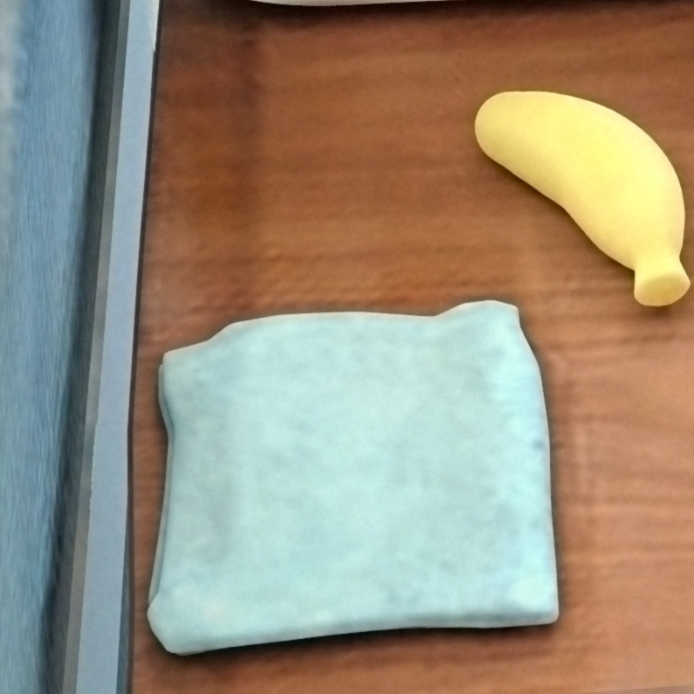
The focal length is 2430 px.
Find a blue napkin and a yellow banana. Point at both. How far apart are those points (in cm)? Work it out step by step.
Blue napkin: pixel (285, 505), depth ≈ 64.7 cm
Yellow banana: pixel (558, 129), depth ≈ 72.9 cm
Offset in the image plane ≈ 12.8 cm
Depth offset = 72.9 − 64.7 = 8.2 cm
Distance = √(offset in the image plane² + depth offset²) = √(12.8² + 8.2²) = 15.2 cm
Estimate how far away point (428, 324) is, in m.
0.694
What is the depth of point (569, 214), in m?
0.728
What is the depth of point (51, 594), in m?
0.646
